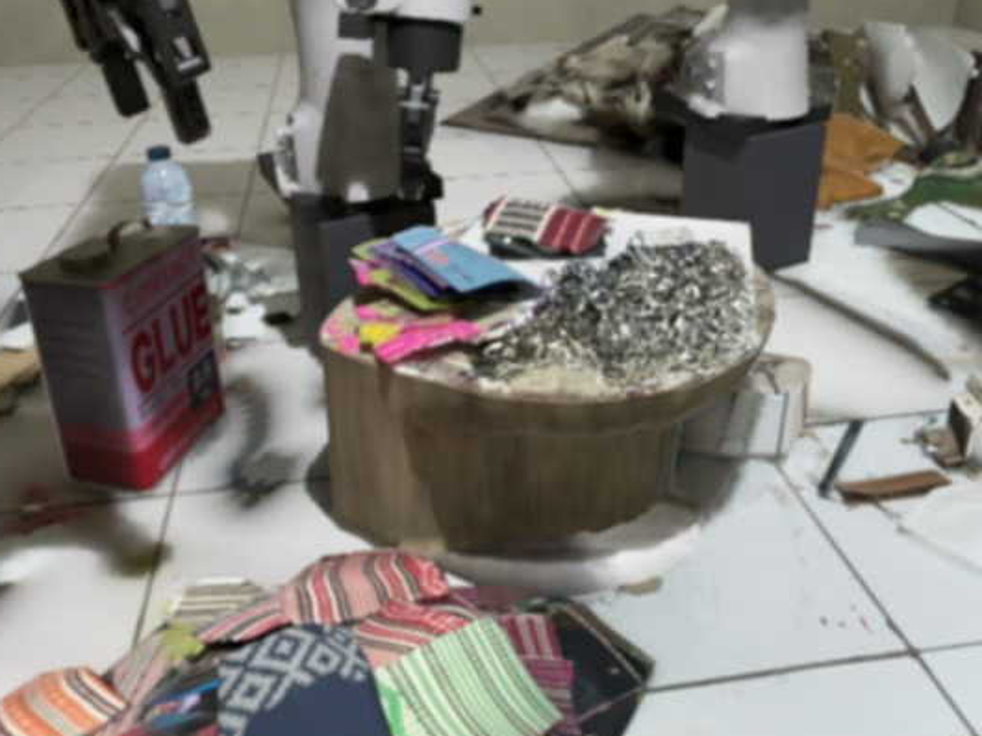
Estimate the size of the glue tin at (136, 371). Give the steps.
Real size ≈ 26.2 cm
Opposite edges: (103, 231), (163, 481)
Apparent size = √((163 − 103)² + (481 − 231)²) = 257 px
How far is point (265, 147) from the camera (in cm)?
202.9
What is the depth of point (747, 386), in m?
0.916
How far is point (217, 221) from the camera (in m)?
1.617
